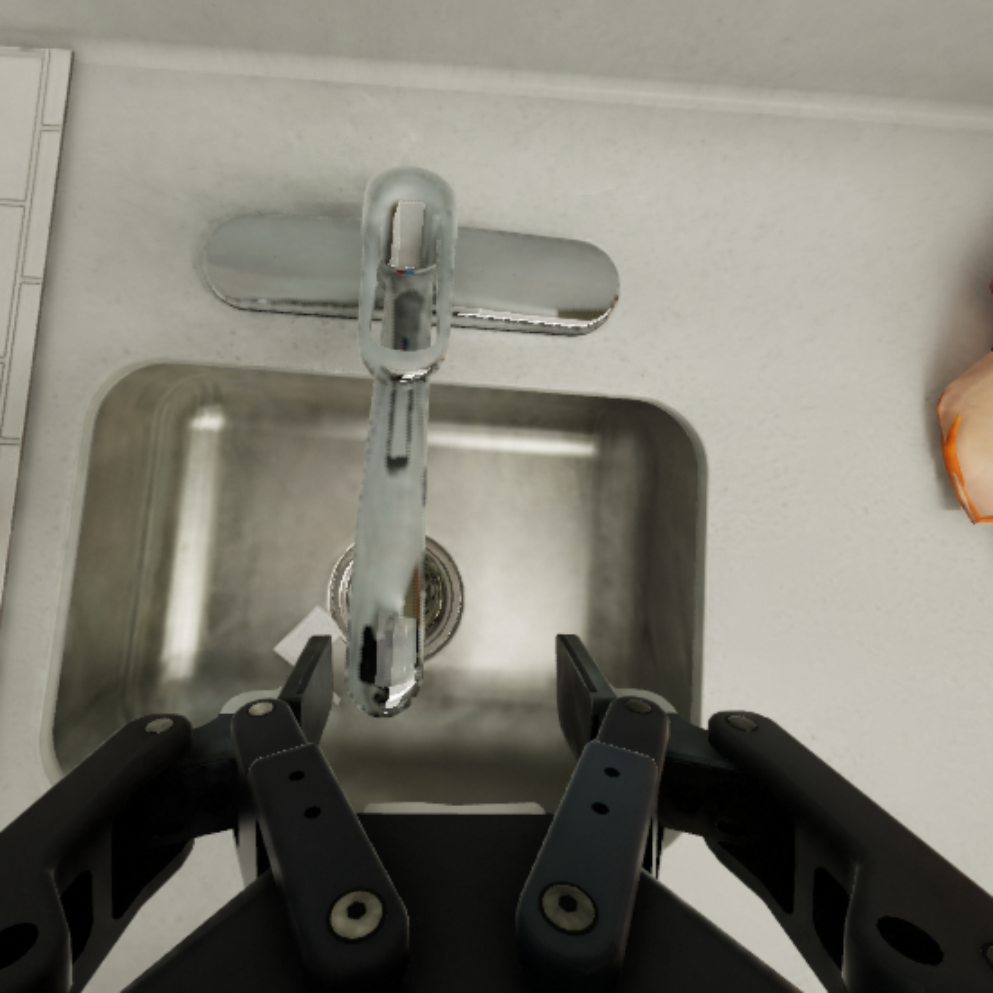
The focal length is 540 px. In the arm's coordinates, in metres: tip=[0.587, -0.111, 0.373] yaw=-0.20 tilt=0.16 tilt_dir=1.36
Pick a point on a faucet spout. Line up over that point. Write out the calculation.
Faucet spout: at (377, 615)
Going straight down, the gripper lands at: (436, 553)
Gap right in the picture ≈ -0.022 m
Gap up in the picture ≈ 0.012 m, after correcting for the viewing angle (in raw pixels, the point is below the landing spot)
Picture right, in the arm's axes = (cos(yaw), sin(yaw)) = (cos(-0.20), sin(-0.20)) = (0.980, -0.199)
Picture up, in the arm's axes = (-sin(yaw), cos(yaw)) = (0.199, 0.980)
Move = gap right × picture right + gap up × picture up = -0.022 × (0.980, -0.199) + 0.012 × (0.199, 0.980) = (-0.019, 0.016) m
Goal = tip + move = (0.587, -0.111) + (-0.019, 0.016) = (0.568, -0.095) m
Length of the move = √((-0.019)² + 0.016²) = 0.025 m
Lined up already (within 0.02 m)? 0.025 ≥ 0.02, so no
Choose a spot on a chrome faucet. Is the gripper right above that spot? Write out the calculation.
Chrome faucet: at (408, 199)
Going straight down, the gripper lands at: (436, 553)
Gap right in the picture ≈ -0.014 m
Gap up in the picture ≈ 0.177 m
Picture right, in the arm's axes = (cos(yaw), sin(yaw)) = (cos(-0.20), sin(-0.20)) = (0.980, -0.199)
Picture up, in the arm's axes = (-sin(yaw), cos(yaw)) = (0.199, 0.980)
Move = gap right × picture right + gap up × picture up = -0.014 × (0.980, -0.199) + 0.177 × (0.199, 0.980) = (0.022, 0.176) m
Goal = tip + move = (0.587, -0.111) + (0.022, 0.176) = (0.609, 0.065) m
Length of the move = √(0.022² + 0.176²) = 0.177 m
Lined up (within 0.02 m)? 0.177 ≥ 0.02, so no
